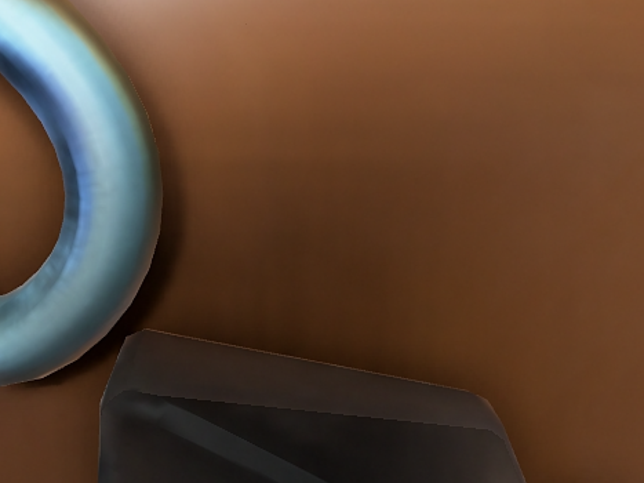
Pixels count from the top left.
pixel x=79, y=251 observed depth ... 6.0 cm
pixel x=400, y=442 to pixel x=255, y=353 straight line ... 1.6 cm
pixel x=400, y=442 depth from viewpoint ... 6.3 cm
